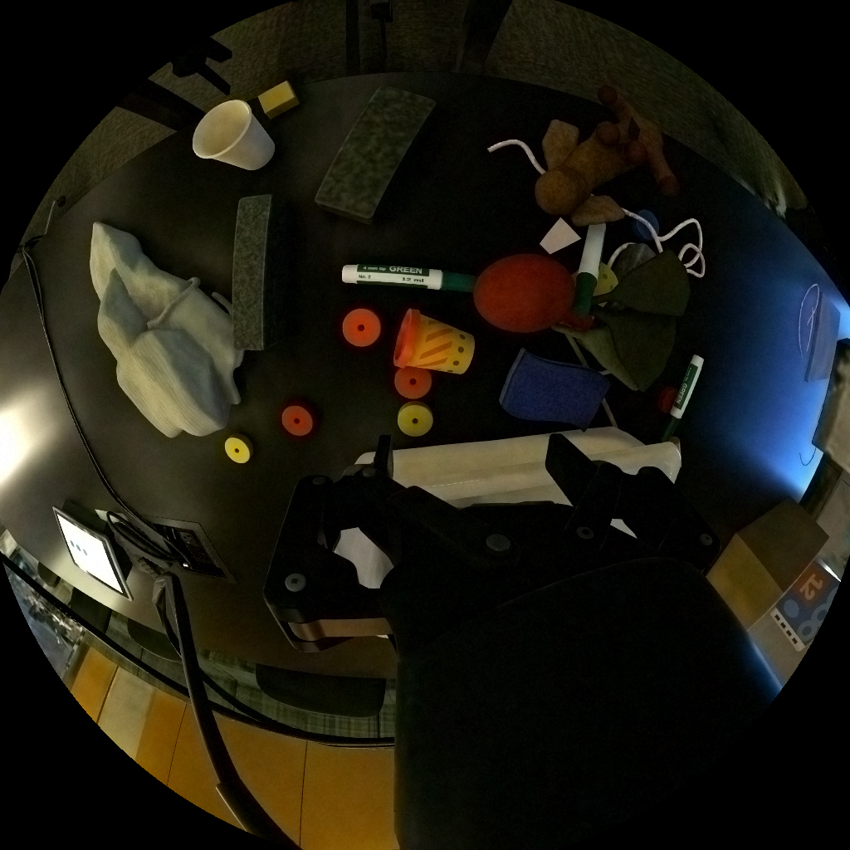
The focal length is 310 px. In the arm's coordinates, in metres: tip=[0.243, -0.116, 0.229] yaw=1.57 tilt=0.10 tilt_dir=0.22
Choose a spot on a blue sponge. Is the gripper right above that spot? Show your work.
Blue sponge: pixel (530, 392)
Where the gripper would land: (444, 373)
Error right in the picture ≈ 0.082 m
Error up in the picture ≈ -0.009 m
Picture right, in the arm's axes = (cos(yaw), sin(yaw)) = (cos(1.57), sin(1.57)) = (0.001, 1.000)
Picture up, in the arm's axes = (-sin(yaw), cos(yaw)) = (-1.000, 0.001)
Move = error right · picture right + error up · picture up = 0.082 · (0.001, 1.000) + (-0.009) · (-1.000, 0.001) = (0.009, 0.082) m
Goal = tip + move = (0.243, -0.116) + (0.009, 0.082) = (0.252, -0.034) m
Distance to move = √(0.009² + 0.082²) = 0.082 m
Lined up (within 0.02 m)? 0.082 ≥ 0.02, so no
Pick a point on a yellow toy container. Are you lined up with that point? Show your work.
Yellow toy container: pixel (428, 353)
Where the gripper would land: (444, 373)
Error right in the picture ≈ -0.019 m
Error up in the picture ≈ 0.030 m
Picture right, in the arm's axes = (cos(yaw), sin(yaw)) = (cos(1.57), sin(1.57)) = (0.001, 1.000)
Picture up, in the arm's axes = (-sin(yaw), cos(yaw)) = (-1.000, 0.001)
Move = error right · picture right + error up · picture up = -0.019 · (0.001, 1.000) + 0.030 · (-1.000, 0.001) = (-0.030, -0.019) m
Goal = tip + move = (0.243, -0.116) + (-0.030, -0.019) = (0.213, -0.135) m
Distance to move = √((-0.030)² + (-0.019)²) = 0.036 m
Lined up (within 0.02 m)? 0.036 ≥ 0.02, so no
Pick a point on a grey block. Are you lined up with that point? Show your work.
Grey block: pixel (376, 155)
Where the gripper would land: (444, 373)
Error right in the picture ≈ -0.064 m
Error up in the picture ≈ 0.195 m
Picture right, in the arm's axes = (cos(yaw), sin(yaw)) = (cos(1.57), sin(1.57)) = (0.001, 1.000)
Picture up, in the arm's axes = (-sin(yaw), cos(yaw)) = (-1.000, 0.001)
Move = error right · picture right + error up · picture up = -0.064 · (0.001, 1.000) + 0.195 · (-1.000, 0.001) = (-0.195, -0.064) m
Goal = tip + move = (0.243, -0.116) + (-0.195, -0.064) = (0.048, -0.180) m
Distance to move = √((-0.195)² + (-0.064)²) = 0.205 m
Lined up (within 0.02 m)? 0.205 ≥ 0.02, so no
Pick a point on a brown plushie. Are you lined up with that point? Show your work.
Brown plushie: pixel (619, 145)
Where the gripper would land: (444, 373)
Error right in the picture ≈ 0.137 m
Error up in the picture ≈ 0.238 m
Picture right, in the arm's axes = (cos(yaw), sin(yaw)) = (cos(1.57), sin(1.57)) = (0.001, 1.000)
Picture up, in the arm's axes = (-sin(yaw), cos(yaw)) = (-1.000, 0.001)
Move = error right · picture right + error up · picture up = 0.137 · (0.001, 1.000) + 0.238 · (-1.000, 0.001) = (-0.238, 0.137) m
Goal = tip + move = (0.243, -0.116) + (-0.238, 0.137) = (0.005, 0.021) m
Distance to move = √((-0.238)² + 0.137²) = 0.275 m
Lined up (within 0.02 m)? 0.275 ≥ 0.02, so no
